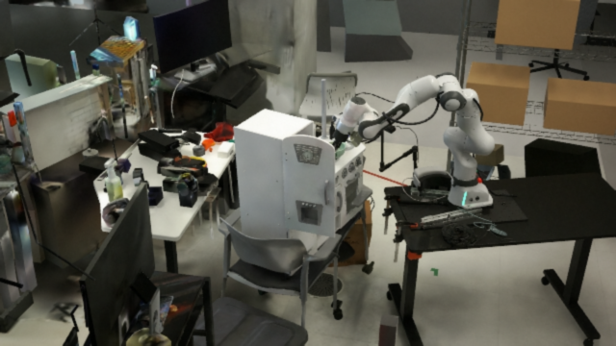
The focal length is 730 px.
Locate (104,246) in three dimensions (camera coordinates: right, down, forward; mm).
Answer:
(-649, 235, 2332)

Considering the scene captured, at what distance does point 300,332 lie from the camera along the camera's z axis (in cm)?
365.1

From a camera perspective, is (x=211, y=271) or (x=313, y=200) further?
(x=211, y=271)

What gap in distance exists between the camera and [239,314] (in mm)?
3761

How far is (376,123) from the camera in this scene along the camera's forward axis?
335.4 cm

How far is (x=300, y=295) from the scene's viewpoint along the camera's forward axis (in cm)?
369.3

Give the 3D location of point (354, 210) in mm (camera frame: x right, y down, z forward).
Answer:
(266, 217, 4171)

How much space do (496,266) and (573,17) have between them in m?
1.58

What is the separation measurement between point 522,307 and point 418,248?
1157mm

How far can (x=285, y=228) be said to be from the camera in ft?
11.75

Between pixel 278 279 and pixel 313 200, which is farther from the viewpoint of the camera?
pixel 278 279

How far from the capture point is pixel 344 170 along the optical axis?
3.93 metres

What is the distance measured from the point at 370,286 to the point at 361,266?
8.34 inches

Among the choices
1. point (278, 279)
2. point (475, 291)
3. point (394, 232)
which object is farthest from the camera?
point (394, 232)

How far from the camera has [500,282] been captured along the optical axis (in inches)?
176.44

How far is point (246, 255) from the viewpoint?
3.69m

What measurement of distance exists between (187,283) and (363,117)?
3.710 feet
